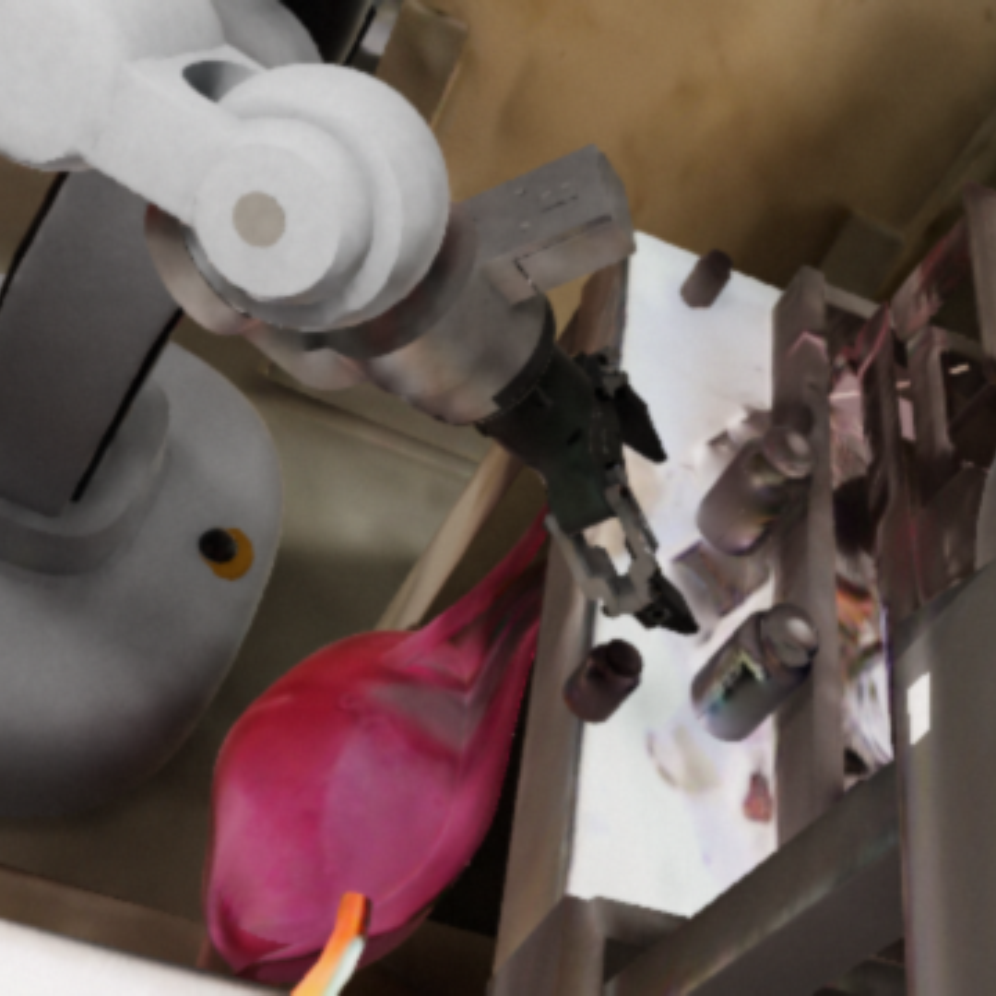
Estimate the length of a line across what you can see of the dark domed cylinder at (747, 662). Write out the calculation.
Actual span ≈ 4.7 cm
Endpoints: (725, 640), (785, 701)
Span in the image = √((785 - 725)² + (701 - 640)²) = 86 px
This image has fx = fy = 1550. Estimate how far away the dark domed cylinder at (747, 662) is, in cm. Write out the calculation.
Distance from the camera = focal length · actual span / span in the image = 1550 · 4.7 / 86 = 84.7 cm
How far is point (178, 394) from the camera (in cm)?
170.3
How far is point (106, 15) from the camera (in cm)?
51.5
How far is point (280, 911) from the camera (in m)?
1.082
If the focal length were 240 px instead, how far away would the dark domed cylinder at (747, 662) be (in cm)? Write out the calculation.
Distance from the camera = focal length · actual span / span in the image = 240 · 4.7 / 86 = 13.1 cm
